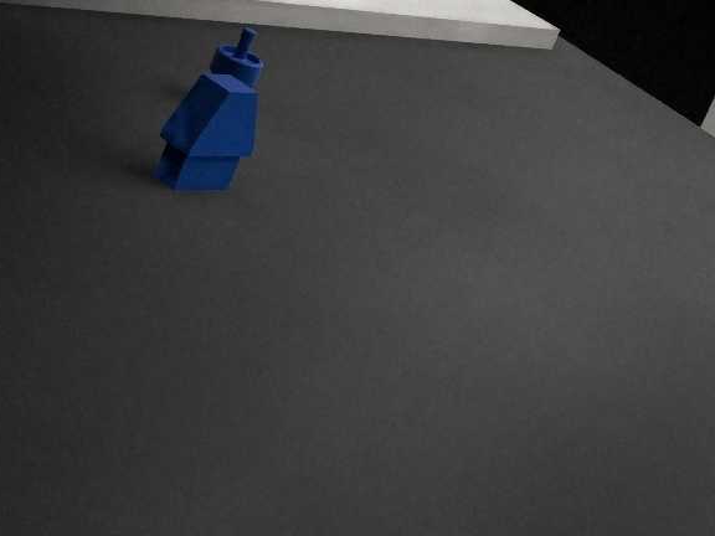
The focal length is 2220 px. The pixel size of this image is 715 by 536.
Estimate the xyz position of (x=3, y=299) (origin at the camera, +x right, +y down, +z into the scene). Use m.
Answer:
(-0.065, 0.006, 0.406)

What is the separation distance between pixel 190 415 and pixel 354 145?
0.20m

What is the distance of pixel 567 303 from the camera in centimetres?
53.1

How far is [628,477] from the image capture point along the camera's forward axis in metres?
0.45

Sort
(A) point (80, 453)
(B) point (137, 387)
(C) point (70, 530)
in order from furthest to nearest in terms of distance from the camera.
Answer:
(B) point (137, 387)
(A) point (80, 453)
(C) point (70, 530)

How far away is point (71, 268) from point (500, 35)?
1.129 feet

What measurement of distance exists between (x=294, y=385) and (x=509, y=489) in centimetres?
4.5

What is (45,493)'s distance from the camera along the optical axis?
0.35 m

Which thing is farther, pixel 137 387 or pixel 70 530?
pixel 137 387

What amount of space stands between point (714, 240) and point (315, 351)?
0.22 metres

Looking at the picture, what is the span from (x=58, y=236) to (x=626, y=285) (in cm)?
17.3

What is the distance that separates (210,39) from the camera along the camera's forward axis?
0.62 metres

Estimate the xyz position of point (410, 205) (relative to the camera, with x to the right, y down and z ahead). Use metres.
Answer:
(0.013, -0.016, 0.552)

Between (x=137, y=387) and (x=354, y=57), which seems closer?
(x=137, y=387)

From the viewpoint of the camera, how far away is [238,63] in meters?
0.56

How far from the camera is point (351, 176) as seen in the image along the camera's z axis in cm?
55.5

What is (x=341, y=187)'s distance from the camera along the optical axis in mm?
544

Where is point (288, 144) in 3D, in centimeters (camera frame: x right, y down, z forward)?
(-1.7, -3.1, 55.9)

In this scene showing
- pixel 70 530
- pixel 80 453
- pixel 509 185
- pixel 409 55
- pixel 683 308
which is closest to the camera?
pixel 70 530

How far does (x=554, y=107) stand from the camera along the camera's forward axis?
2.309 feet

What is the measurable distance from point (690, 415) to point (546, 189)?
0.14 m

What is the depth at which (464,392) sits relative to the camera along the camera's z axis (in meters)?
0.45

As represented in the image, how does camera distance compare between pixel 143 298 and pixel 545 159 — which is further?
pixel 545 159
